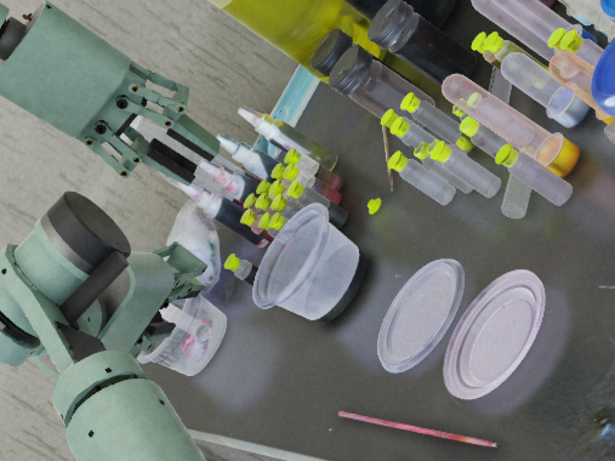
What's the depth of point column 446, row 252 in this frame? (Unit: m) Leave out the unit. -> 1.26
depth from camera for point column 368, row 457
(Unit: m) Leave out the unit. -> 1.19
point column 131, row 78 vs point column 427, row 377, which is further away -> point column 131, row 78
